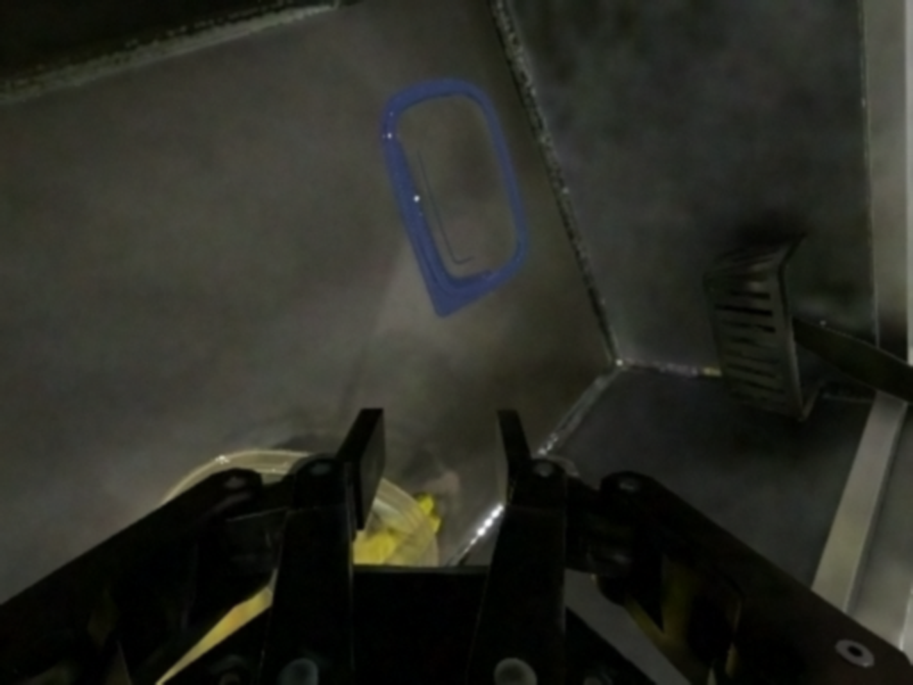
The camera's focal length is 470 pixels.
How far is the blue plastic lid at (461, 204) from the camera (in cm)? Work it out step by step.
Physical span ≈ 15.8 cm
Edges: (421, 84), (490, 291)
Span in the image = √((490 − 421)² + (291 − 84)²) = 218 px
Depth = focal length × physical span / span in the image = 470 × 15.8 / 218 = 34.1 cm
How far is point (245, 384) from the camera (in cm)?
27.5
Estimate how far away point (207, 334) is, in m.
0.259
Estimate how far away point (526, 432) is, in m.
0.434
